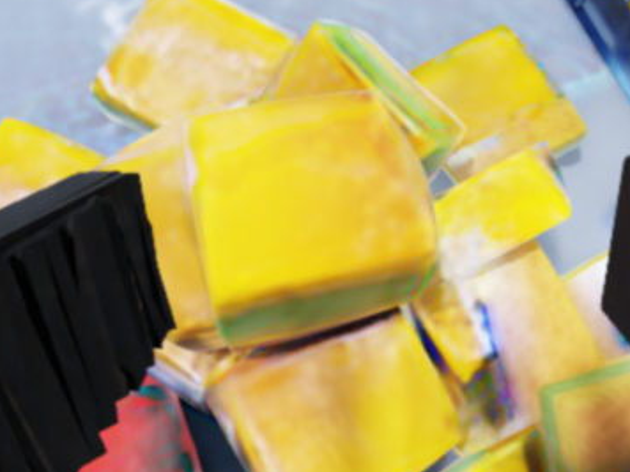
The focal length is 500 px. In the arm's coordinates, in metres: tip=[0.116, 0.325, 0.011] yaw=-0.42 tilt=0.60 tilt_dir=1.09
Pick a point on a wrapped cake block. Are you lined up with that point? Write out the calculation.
Wrapped cake block: at (312, 182)
Spot straight below the gripper: (374, 294)
Offset right in the picture ≈ -0.019 m
Offset up in the picture ≈ 0.034 m
Picture right, in the arm's axes = (cos(yaw), sin(yaw)) = (cos(-0.42), sin(-0.42)) = (0.913, -0.408)
Picture up, in the arm's axes = (-sin(yaw), cos(yaw)) = (0.408, 0.913)
Move = offset right × picture right + offset up × picture up = -0.019 × (0.913, -0.408) + 0.034 × (0.408, 0.913) = (-0.003, 0.039) m
Target = tip + move = (0.116, 0.325) + (-0.003, 0.039) = (0.113, 0.364) m
Distance to move = √((-0.003)² + 0.039²) = 0.039 m
Lined up (within 0.02 m)? 0.039 ≥ 0.02, so no
